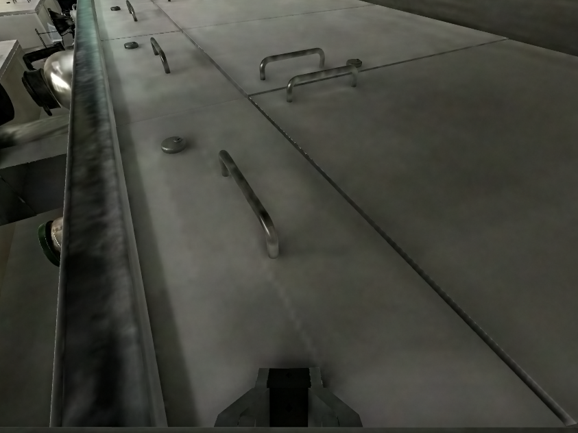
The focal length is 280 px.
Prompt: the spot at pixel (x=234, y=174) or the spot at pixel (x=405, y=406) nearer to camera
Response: spot at pixel (x=405, y=406)

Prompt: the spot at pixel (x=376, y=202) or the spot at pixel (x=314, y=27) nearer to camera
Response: spot at pixel (x=376, y=202)

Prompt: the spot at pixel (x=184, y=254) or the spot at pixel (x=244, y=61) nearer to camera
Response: spot at pixel (x=184, y=254)

